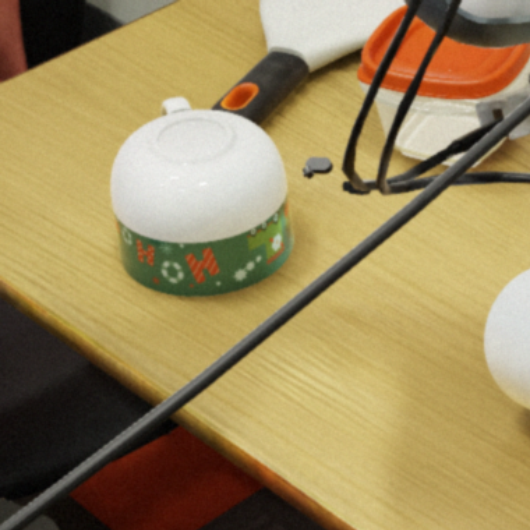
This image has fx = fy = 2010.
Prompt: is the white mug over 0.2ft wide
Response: yes

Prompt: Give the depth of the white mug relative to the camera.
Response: 4.3ft

